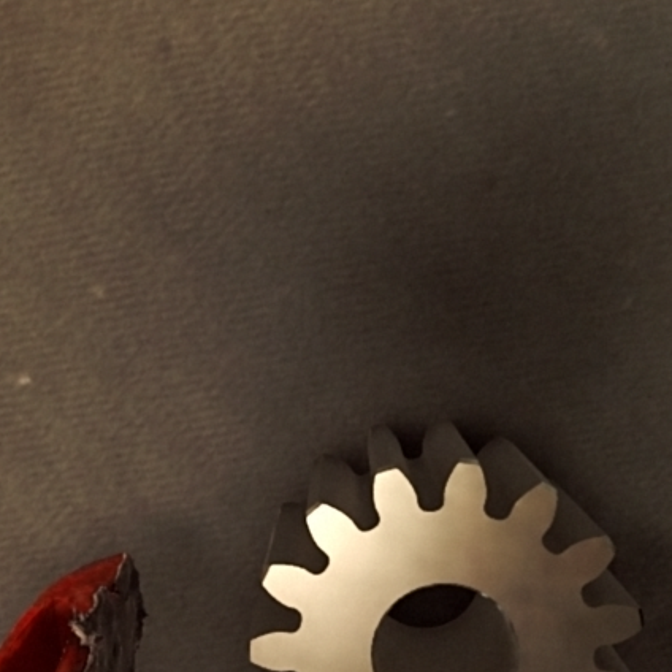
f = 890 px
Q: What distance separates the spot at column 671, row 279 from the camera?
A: 4.6 inches
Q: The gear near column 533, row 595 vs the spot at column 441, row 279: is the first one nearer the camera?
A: Yes
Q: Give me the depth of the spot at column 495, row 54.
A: 4.5 inches
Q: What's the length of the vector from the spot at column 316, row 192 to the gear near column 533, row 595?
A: 2.2 inches
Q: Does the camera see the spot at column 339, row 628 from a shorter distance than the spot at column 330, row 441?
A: Yes
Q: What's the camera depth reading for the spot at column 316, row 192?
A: 4.6 inches
